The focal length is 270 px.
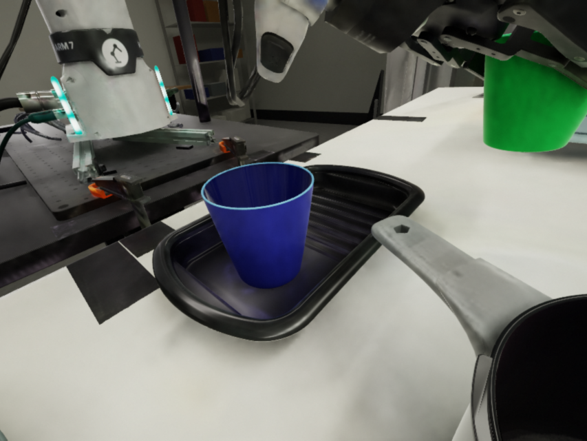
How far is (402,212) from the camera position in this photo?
0.780ft

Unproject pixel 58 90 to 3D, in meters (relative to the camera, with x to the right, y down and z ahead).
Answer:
(-0.341, -0.188, 0.367)

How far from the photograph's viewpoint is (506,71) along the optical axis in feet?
0.64

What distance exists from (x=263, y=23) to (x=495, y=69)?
0.551 feet

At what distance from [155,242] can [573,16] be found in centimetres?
32.6

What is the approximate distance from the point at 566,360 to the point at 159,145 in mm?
595

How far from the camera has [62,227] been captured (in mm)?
290

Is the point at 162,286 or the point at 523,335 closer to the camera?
the point at 523,335

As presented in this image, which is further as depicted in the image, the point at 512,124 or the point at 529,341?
the point at 512,124

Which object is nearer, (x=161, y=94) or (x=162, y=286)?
(x=162, y=286)

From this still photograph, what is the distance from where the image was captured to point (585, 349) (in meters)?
0.10

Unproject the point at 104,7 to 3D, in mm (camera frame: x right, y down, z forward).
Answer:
(-257, -289, 348)

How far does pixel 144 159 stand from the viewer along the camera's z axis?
0.45 metres

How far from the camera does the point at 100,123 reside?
39.3 centimetres

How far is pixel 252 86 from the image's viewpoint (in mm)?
267

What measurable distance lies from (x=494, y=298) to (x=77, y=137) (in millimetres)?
528

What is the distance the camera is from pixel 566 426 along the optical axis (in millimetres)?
121
